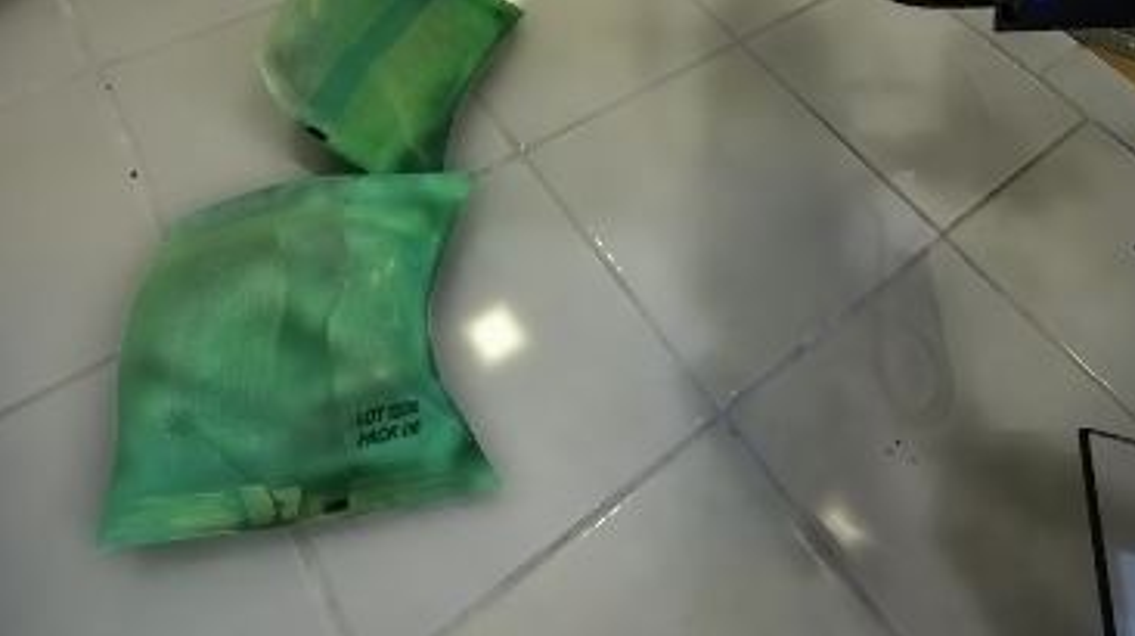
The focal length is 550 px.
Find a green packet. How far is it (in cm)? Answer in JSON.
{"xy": [231, 314], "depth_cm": 14.1}
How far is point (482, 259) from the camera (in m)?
0.181
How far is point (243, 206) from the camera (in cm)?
17.1
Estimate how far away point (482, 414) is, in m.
0.159
